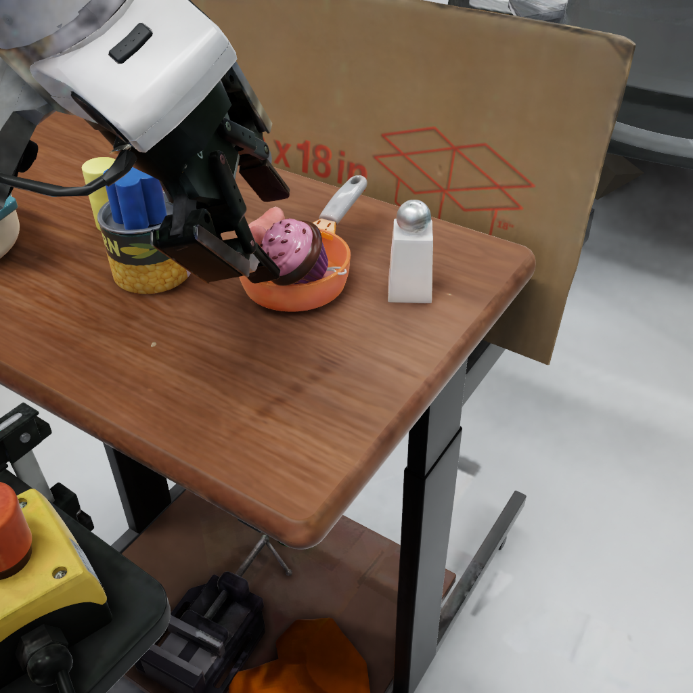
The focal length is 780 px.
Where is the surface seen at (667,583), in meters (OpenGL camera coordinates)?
(0.523, -0.385, -1.265)

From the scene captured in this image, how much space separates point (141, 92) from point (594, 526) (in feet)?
3.988

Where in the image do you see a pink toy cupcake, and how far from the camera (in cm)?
(283,239), 54.5 cm

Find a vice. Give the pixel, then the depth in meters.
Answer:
(208, 656), 1.086 meters

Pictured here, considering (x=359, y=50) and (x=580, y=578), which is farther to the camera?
(x=580, y=578)

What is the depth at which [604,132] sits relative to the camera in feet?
2.027

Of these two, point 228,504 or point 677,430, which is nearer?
point 228,504

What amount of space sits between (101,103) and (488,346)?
0.535 m

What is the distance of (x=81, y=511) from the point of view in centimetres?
60.7

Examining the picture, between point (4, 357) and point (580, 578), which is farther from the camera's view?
point (580, 578)

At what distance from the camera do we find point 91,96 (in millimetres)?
340

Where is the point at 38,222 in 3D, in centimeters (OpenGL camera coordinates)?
(-27.8, 11.2, -70.1)

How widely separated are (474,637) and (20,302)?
0.883 m

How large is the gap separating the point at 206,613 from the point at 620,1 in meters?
1.199

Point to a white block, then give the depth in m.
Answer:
(416, 275), 0.589 m

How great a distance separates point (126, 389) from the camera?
0.535 meters

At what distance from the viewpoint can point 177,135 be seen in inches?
16.18

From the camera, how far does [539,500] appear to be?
139.4cm

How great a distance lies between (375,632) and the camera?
114.0 centimetres

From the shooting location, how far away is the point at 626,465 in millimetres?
1454
